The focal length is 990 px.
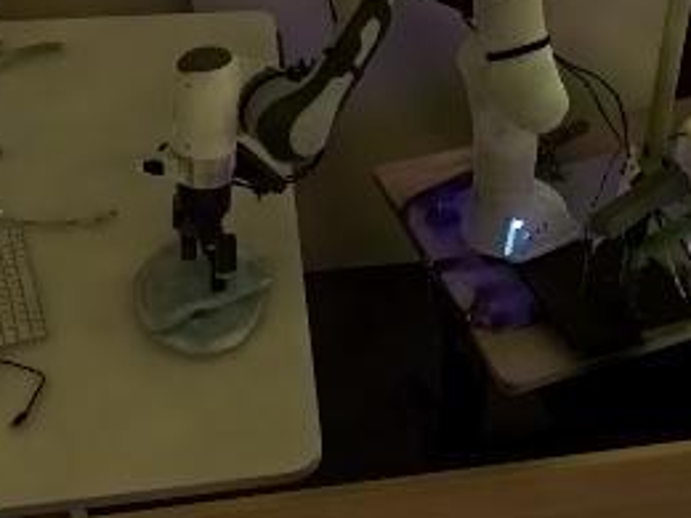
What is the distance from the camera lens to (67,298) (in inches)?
60.51

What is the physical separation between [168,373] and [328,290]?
1.553 metres

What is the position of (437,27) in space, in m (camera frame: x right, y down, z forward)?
(0.240, -0.601, 2.551)

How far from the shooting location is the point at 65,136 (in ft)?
6.209

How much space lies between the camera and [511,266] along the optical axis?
184.7cm

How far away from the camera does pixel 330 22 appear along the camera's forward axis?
251.4 cm

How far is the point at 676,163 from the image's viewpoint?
4.925 feet

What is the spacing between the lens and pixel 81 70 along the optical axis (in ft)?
6.860

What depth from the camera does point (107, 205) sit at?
172.0 centimetres

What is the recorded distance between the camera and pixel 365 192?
2.852m

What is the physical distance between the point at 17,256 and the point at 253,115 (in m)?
0.514

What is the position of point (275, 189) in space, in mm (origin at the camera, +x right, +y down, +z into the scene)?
(-97, -99, 1420)

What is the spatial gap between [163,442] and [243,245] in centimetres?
41.1

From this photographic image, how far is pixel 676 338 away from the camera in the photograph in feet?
5.603

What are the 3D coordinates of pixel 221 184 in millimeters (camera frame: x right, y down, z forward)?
(-166, -103, 1380)
